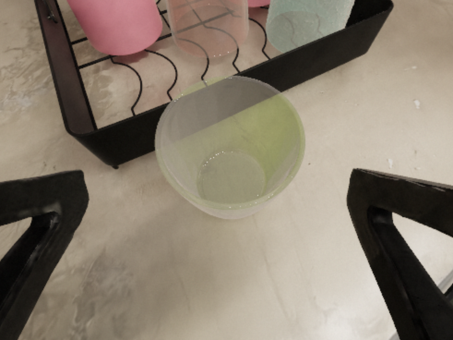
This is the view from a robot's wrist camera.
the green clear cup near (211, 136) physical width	8.3 centimetres
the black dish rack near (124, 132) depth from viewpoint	16.9 centimetres
